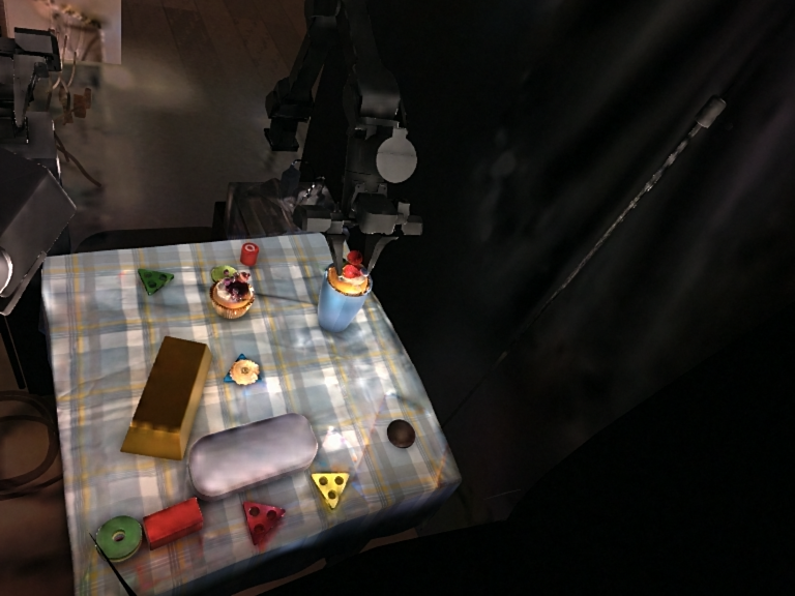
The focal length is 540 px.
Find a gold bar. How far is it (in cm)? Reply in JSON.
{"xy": [152, 433], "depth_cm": 65.2}
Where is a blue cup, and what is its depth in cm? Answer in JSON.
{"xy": [345, 310], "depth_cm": 84.1}
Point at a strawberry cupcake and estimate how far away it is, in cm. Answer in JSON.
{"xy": [356, 282], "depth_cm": 81.2}
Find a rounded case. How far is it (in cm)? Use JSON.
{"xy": [238, 454], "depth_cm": 67.2}
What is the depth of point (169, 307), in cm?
81.9
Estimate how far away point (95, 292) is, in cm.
79.7
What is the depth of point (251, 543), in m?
0.645
